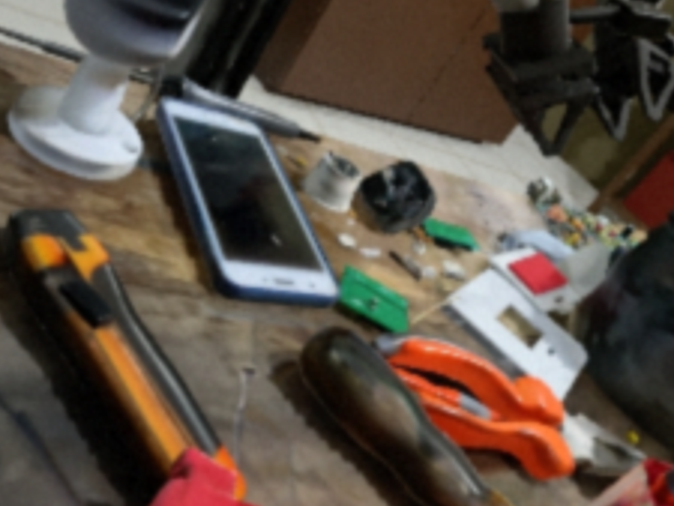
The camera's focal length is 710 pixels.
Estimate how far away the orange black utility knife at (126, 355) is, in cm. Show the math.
True span: about 3.2 cm
Opposite edges: (81, 383), (155, 338)
Apparent span = sqrt((155 - 81)^2 + (383 - 338)^2) = 87 px
Depth = focal length * true span / apparent span = 710 * 3.2 / 87 = 26.1 cm
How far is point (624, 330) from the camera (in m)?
0.461
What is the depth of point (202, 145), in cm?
43.1
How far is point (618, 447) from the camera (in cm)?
39.0
